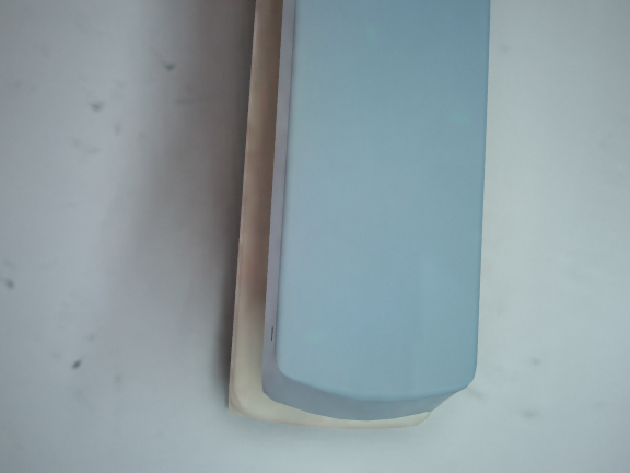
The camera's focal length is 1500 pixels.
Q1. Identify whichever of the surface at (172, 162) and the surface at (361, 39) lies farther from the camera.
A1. The surface at (172, 162), by depth.

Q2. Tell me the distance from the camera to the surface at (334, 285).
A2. It's 23.5 cm away.

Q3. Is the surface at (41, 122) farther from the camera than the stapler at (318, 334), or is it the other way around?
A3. Farther: the surface at (41, 122)

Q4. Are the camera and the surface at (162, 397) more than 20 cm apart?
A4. Yes

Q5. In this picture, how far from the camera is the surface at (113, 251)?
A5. It's 29.6 cm away.

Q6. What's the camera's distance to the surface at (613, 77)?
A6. Looks like 30.8 cm.

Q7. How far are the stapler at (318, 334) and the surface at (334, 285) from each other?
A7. ~0.8 cm

